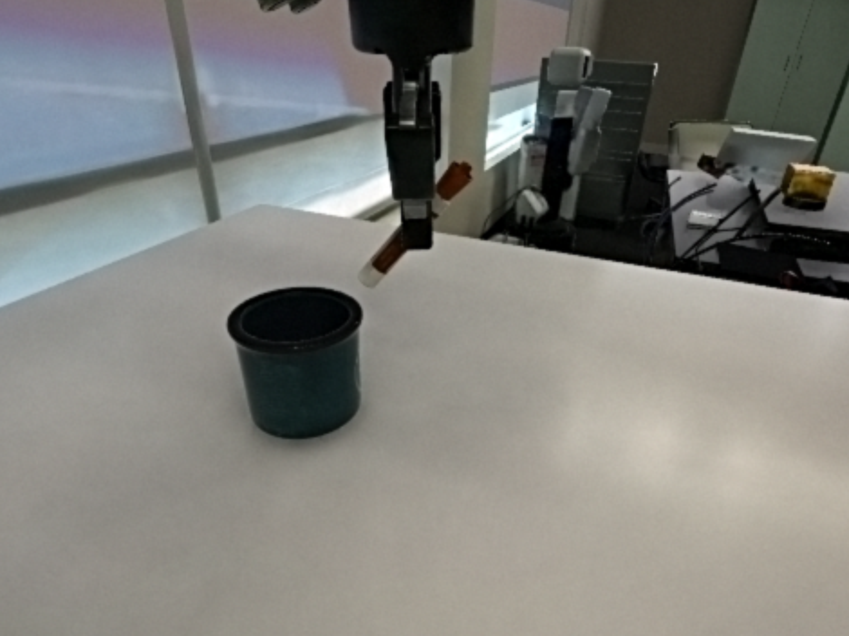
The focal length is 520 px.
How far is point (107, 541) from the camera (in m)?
0.333
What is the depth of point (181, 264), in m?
0.716
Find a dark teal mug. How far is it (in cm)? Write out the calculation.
Pixel: (298, 336)
Edge pixels: (294, 287), (294, 439)
Apparent span = 439 − 287 = 152 px
Real span ≈ 12.9 cm
Depth = focal length × real span / apparent span = 520 × 12.9 / 152 = 44.1 cm
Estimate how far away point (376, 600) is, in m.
0.305
